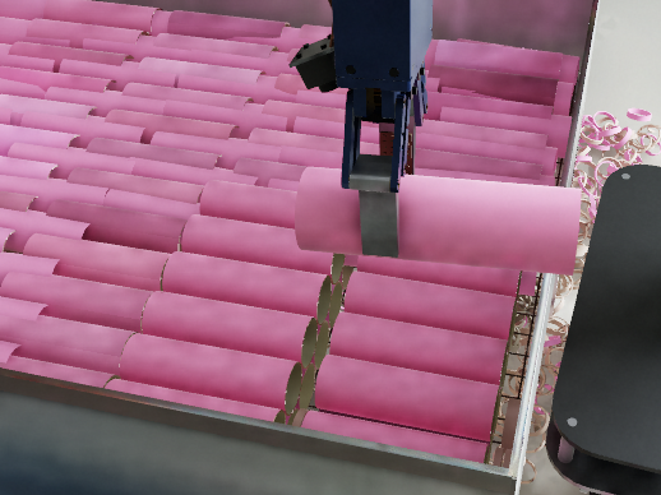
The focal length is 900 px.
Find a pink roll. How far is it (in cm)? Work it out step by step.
Position in the image: (477, 227)
Edge pixels: (295, 208), (578, 232)
Apparent size = sqrt((578 - 295)**2 + (232 - 208)**2) = 284 px
True size ~ 16.9 cm
Depth = focal length * true size / apparent size = 900 * 16.9 / 284 = 53.6 cm
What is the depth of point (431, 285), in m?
0.922
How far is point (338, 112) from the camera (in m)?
1.152
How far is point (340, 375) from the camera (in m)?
0.854
